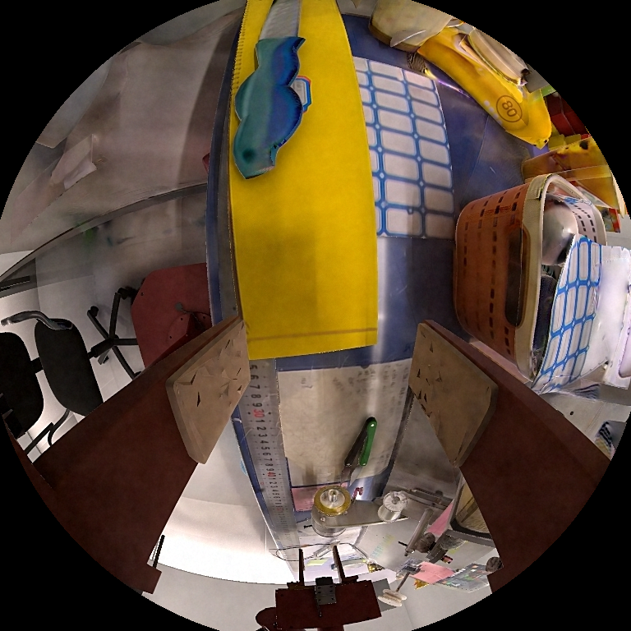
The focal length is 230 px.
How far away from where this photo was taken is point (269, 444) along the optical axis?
0.206 meters

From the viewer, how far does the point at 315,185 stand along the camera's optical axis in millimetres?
110

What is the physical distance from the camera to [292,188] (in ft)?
0.356

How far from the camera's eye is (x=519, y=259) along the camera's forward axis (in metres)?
0.100

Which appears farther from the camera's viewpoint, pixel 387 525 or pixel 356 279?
pixel 387 525

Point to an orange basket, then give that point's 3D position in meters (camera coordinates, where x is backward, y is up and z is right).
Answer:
(490, 226), at (-0.121, 0.064, 0.127)

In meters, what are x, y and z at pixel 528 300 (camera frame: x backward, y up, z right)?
(-0.094, 0.009, 0.128)

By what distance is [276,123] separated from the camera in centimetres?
8.4

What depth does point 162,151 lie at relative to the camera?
0.382 metres

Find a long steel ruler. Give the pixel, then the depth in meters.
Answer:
[263, 432], 0.200 meters

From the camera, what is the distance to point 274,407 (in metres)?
0.194

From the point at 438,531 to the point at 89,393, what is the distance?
0.995 meters

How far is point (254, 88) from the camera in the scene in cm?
7.7

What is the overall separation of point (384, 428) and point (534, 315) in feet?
0.607

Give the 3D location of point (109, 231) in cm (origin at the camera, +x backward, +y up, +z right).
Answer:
(-74.1, 41.7, -102.0)

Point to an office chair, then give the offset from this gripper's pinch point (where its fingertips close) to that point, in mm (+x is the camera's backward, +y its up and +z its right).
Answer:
(68, 381), offset (-379, -231, -914)

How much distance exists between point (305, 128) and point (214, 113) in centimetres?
41.5

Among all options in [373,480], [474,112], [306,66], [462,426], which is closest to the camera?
[462,426]

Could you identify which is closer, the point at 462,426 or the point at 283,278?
the point at 462,426
